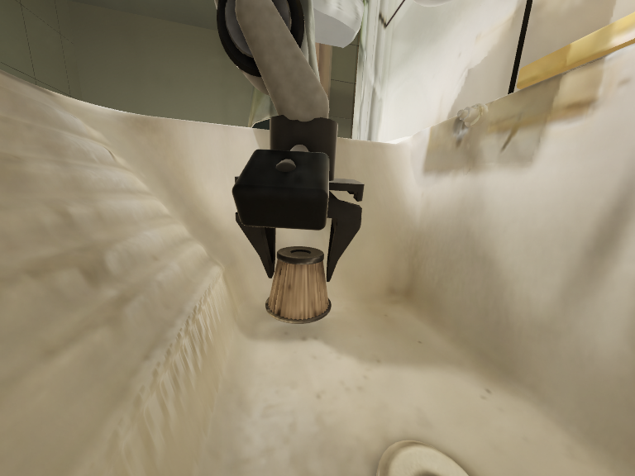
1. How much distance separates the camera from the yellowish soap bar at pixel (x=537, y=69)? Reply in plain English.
The camera sees the yellowish soap bar at pixel (x=537, y=69) at a depth of 16.1cm.
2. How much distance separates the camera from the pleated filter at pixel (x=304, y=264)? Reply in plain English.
The camera sees the pleated filter at pixel (x=304, y=264) at a depth of 19.7cm.
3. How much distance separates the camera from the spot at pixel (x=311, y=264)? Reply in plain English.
The camera sees the spot at pixel (x=311, y=264) at a depth of 20.2cm.
